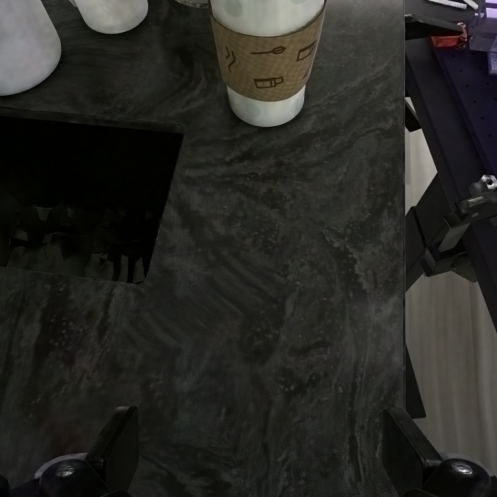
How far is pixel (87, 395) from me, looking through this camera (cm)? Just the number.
27.6
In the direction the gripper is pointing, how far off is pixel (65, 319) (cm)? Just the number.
13.0
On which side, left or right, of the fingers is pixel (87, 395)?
left
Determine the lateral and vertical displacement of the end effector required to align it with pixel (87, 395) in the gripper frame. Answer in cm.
10.6 to the left, 3.6 down
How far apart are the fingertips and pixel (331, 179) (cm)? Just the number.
21.6
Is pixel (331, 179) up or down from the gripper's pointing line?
up
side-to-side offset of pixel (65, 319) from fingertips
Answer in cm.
12.9 to the left
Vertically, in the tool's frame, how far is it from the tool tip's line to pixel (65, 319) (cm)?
0.7 up
